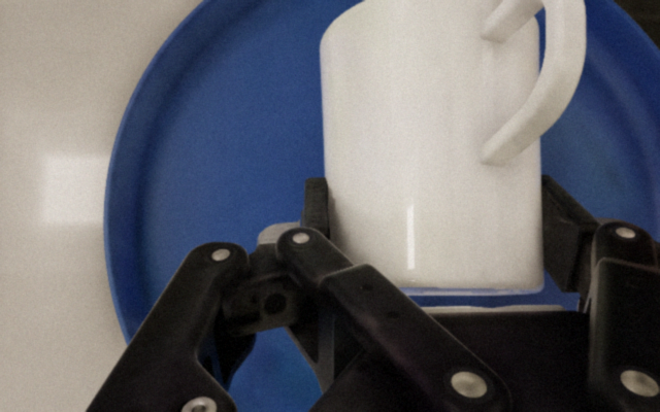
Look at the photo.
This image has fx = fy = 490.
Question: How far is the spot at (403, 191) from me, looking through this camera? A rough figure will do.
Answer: 13 centimetres

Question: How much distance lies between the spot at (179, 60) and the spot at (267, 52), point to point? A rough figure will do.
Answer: 4 centimetres

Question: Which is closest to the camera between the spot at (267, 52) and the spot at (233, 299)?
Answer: The spot at (233, 299)

